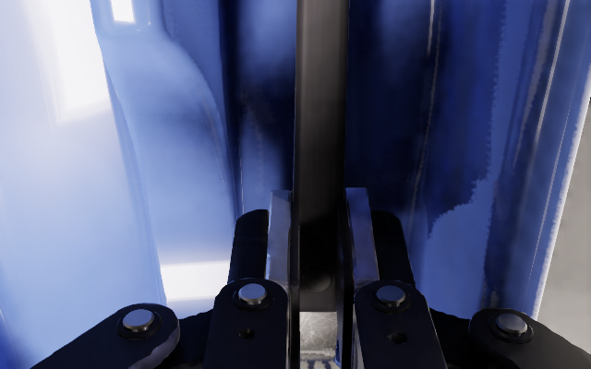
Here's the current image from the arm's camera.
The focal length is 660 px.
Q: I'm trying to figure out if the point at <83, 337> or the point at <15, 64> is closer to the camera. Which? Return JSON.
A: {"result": "point at <83, 337>"}
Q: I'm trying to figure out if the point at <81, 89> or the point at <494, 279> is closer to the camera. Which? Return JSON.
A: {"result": "point at <494, 279>"}
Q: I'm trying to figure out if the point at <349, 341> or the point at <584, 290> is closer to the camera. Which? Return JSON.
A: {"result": "point at <349, 341>"}
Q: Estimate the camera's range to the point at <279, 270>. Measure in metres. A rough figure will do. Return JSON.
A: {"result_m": 0.12}
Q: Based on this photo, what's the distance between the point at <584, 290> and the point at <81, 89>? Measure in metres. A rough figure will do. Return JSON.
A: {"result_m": 0.14}
